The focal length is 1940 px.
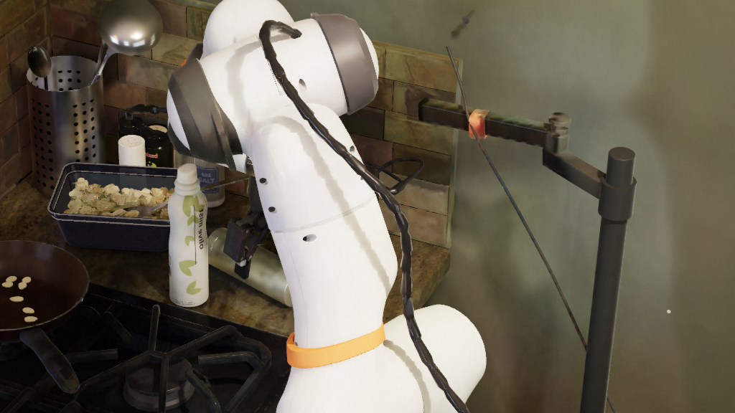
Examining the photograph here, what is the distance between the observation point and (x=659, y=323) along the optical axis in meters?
2.67

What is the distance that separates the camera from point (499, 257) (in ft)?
8.92

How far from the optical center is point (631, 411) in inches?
108.51

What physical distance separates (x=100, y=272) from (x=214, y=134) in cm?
77.9

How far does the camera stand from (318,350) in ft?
6.17

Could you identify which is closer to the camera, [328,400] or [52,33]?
[328,400]

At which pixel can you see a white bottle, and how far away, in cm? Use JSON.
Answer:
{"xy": [189, 281], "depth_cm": 255.8}

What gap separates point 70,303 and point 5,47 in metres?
0.45

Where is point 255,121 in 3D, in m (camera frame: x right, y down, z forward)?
(-0.110, -0.084, 1.910)

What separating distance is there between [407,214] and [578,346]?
0.31 meters

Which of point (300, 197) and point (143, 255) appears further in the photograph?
point (143, 255)

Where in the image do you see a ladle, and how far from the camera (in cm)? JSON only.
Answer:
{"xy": [137, 17], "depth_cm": 266.4}

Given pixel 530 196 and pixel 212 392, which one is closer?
pixel 212 392

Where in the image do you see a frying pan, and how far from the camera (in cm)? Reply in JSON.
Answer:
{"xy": [65, 290], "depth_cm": 249.0}

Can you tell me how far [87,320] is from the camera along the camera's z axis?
100.91 inches

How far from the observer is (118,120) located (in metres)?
2.85

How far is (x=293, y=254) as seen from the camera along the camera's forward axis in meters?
1.89

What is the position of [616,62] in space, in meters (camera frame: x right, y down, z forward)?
(0.321, -0.185, 2.497)

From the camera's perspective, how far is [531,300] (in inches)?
107.59

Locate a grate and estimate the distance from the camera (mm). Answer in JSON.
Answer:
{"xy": [241, 342], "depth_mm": 2463}

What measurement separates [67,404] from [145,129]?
34.8 centimetres
